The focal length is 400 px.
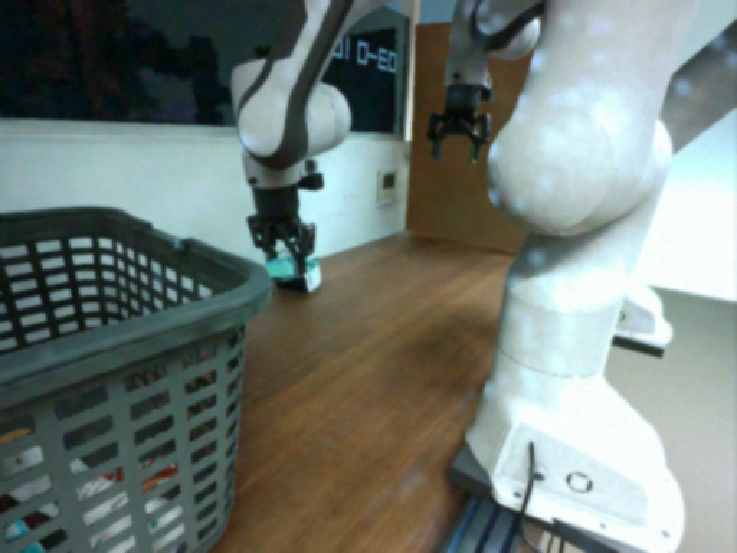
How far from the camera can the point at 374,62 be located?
53.69 inches

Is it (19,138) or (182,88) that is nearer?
(19,138)

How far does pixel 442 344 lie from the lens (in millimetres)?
790

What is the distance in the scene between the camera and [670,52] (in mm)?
286

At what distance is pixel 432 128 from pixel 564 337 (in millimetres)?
701

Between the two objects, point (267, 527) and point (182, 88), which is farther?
point (182, 88)

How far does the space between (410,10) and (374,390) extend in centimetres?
143.0

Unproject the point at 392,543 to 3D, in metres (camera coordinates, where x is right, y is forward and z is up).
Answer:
(0.024, 0.403, -0.270)

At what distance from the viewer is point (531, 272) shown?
0.393m

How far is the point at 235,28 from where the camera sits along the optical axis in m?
0.919

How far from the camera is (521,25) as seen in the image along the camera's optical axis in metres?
0.704

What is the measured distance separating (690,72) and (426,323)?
0.627 m

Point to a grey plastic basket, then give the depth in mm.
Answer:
(107, 408), 246 mm

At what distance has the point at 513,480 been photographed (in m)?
0.425

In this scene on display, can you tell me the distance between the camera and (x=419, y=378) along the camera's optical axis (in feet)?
2.229

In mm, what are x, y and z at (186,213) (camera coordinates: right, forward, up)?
(-403, 882, 139)

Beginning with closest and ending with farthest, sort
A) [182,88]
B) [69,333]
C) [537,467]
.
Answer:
[537,467] < [69,333] < [182,88]

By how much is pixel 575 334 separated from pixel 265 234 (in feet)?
1.689
